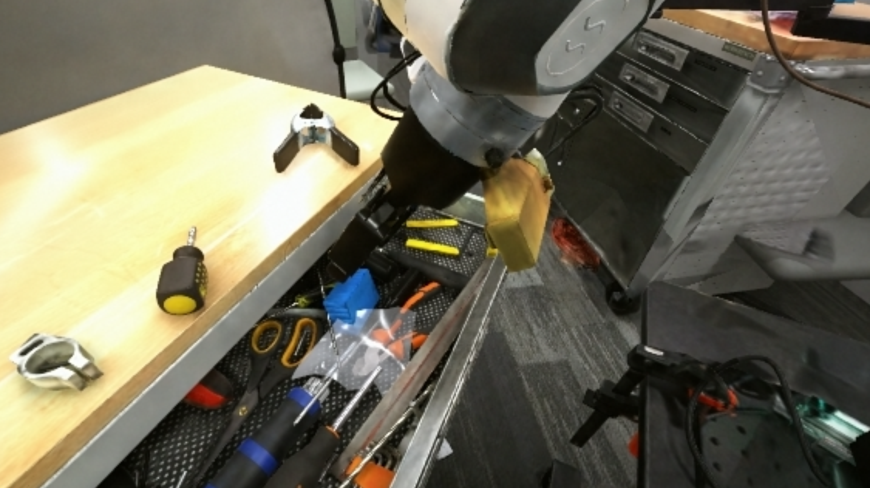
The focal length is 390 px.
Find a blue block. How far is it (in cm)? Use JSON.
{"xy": [363, 288], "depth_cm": 43.8}
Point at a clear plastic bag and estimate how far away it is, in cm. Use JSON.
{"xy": [376, 337], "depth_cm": 40.9}
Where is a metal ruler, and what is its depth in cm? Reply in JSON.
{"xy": [421, 368], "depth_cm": 39.8}
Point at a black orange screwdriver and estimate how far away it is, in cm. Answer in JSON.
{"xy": [305, 476], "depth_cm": 30.5}
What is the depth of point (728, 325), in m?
0.501
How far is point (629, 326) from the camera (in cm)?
138.8
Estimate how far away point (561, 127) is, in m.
1.610
